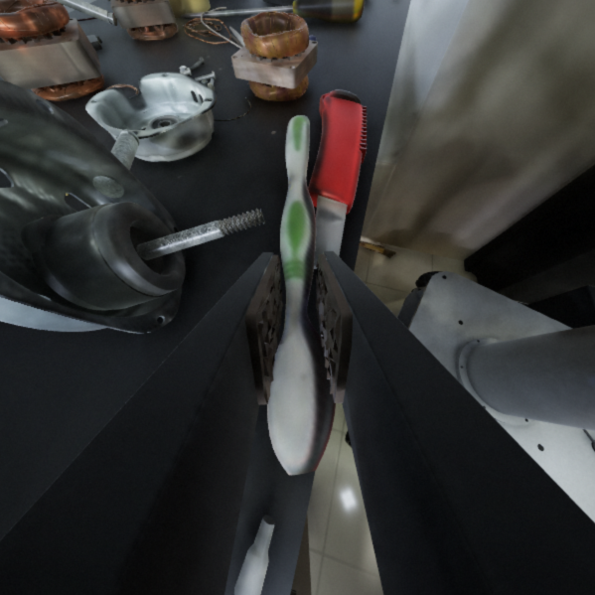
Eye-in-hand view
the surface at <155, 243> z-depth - 0.093 m.
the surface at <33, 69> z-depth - 0.174 m.
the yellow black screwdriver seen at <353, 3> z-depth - 0.262 m.
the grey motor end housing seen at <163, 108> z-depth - 0.180 m.
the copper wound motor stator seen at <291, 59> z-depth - 0.172 m.
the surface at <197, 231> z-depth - 0.093 m.
